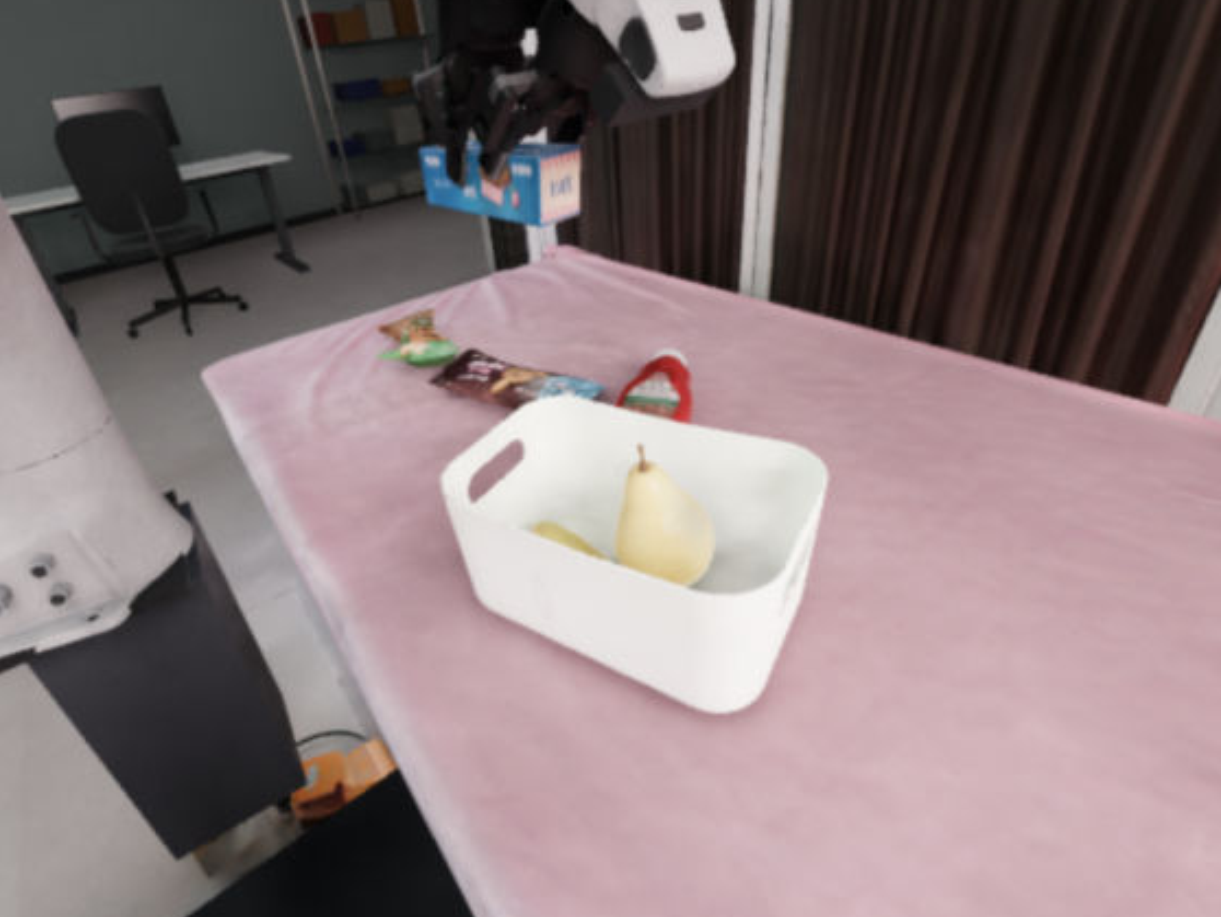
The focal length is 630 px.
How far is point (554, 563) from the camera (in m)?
0.386
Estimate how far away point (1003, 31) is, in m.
0.665
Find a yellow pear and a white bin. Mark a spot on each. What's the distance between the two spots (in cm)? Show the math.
Yellow pear: pixel (648, 532), depth: about 43.5 cm
White bin: pixel (764, 552), depth: about 47.5 cm
Gap in the image plane: about 9.9 cm
Depth gap = 47.5 - 43.5 = 4.0 cm
Total distance = sqrt(gap in the image plane^2 + depth gap^2) = sqrt(9.9^2 + 4.0^2) = 10.7 cm
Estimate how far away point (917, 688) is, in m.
0.383
